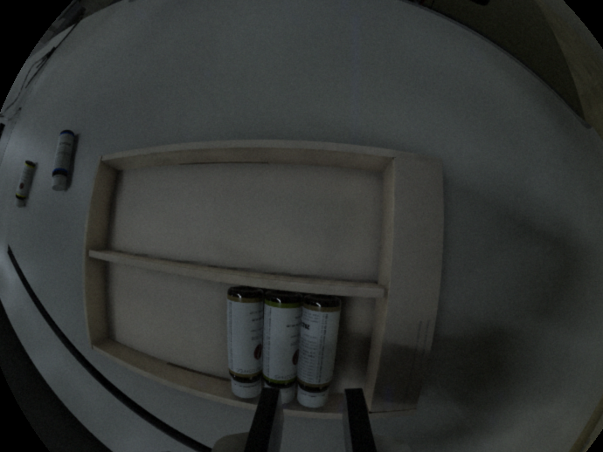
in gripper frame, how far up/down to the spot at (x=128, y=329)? The up/down move of the end effector in its own frame that lines it up with the spot at (x=128, y=329) is 21 mm down.
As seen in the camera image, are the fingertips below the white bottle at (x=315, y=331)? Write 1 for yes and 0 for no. 1.
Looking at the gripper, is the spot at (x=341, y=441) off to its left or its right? In this image, the spot at (x=341, y=441) sits on the gripper's right.
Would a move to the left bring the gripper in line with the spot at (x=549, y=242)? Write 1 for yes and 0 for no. 0
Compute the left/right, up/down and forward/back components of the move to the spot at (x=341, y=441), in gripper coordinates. The fingertips will meet the spot at (x=341, y=441) after a gripper-frame move of 22 mm right, 113 mm down and 54 mm forward.
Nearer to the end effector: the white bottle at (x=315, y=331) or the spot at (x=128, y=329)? Of the spot at (x=128, y=329) and the white bottle at (x=315, y=331), the fingers are closer to the white bottle at (x=315, y=331).
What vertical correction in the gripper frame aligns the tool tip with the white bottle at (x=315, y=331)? The TCP, moving up or down in the gripper's frame to center on the white bottle at (x=315, y=331), needs to go 10 mm up.
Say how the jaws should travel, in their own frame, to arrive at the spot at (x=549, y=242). In the end effector's own frame, reaching the spot at (x=549, y=242) takes a move of 242 mm right, 58 mm up and 85 mm forward.
